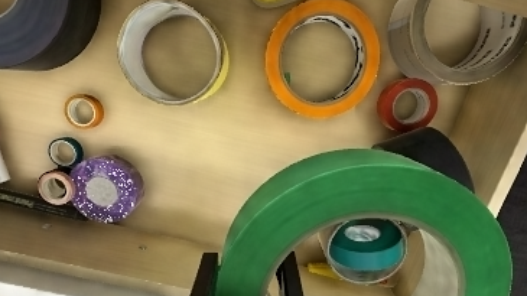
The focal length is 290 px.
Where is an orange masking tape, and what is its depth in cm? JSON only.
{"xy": [290, 22], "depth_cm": 26.3}
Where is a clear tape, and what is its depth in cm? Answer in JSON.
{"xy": [506, 46], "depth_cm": 24.8}
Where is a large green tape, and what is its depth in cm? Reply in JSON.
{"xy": [480, 288], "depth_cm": 11.4}
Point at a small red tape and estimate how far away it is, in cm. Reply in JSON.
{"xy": [393, 123], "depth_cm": 29.0}
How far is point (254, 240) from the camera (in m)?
0.108
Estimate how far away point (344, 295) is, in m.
0.317
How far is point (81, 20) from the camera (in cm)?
26.2
